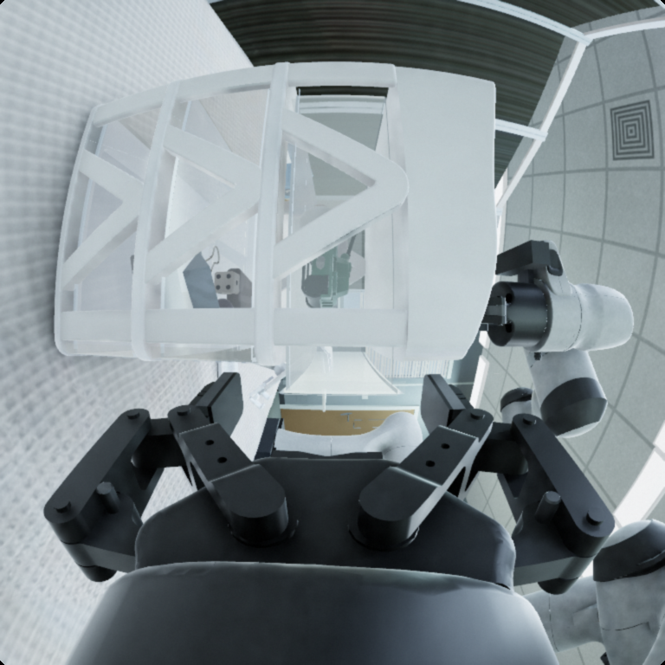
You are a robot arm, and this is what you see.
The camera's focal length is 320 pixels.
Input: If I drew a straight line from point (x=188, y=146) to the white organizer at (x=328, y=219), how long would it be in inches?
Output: approx 3.1 in
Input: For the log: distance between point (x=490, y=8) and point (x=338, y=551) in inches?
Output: Estimated: 52.8 in.
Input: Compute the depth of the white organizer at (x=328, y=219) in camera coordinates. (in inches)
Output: Depth: 4.9 in.
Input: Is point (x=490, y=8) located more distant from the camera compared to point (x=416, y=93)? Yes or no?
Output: yes
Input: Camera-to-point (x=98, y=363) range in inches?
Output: 6.7 in.
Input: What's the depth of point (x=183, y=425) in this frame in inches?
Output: Estimated at 3.7 in.
